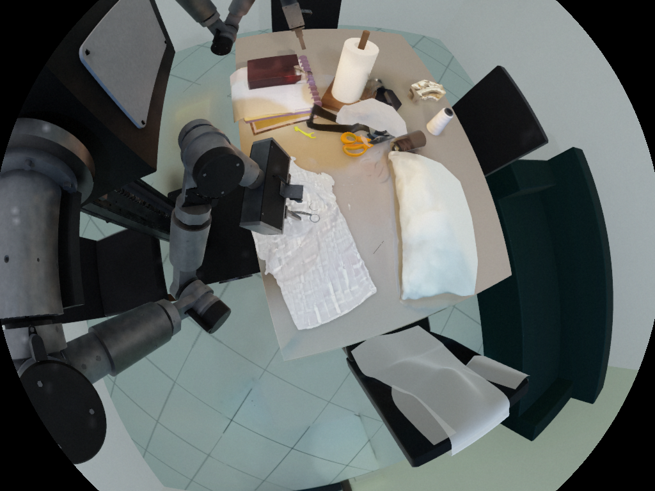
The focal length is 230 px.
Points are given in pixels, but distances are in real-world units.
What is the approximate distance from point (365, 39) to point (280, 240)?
0.559 meters

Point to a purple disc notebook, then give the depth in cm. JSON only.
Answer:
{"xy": [302, 59], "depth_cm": 62.1}

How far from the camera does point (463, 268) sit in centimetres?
53.9

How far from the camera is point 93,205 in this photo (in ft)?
1.032

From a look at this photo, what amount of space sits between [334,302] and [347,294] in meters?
0.039

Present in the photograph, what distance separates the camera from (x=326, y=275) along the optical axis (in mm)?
554

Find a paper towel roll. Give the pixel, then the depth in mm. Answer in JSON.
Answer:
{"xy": [346, 76], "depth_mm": 516}

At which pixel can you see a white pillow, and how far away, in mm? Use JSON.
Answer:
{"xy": [450, 266], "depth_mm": 519}

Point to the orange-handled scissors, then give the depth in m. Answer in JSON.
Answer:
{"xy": [384, 138], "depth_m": 0.628}

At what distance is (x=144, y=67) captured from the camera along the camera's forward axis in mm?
168

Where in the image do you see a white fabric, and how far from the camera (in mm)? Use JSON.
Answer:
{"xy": [386, 117], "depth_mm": 602}

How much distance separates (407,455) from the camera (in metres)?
0.344

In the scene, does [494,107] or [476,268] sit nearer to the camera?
[476,268]

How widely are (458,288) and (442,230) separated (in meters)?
0.170

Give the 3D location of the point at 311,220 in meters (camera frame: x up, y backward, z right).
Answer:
(0.062, -0.566, -0.039)

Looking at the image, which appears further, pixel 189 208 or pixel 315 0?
pixel 315 0

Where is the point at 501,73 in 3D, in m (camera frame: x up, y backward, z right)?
(0.712, -0.573, 0.720)

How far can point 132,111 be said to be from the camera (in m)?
0.161

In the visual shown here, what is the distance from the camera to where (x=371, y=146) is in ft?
2.023

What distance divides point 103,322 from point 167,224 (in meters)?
0.662

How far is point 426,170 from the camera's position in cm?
55.5
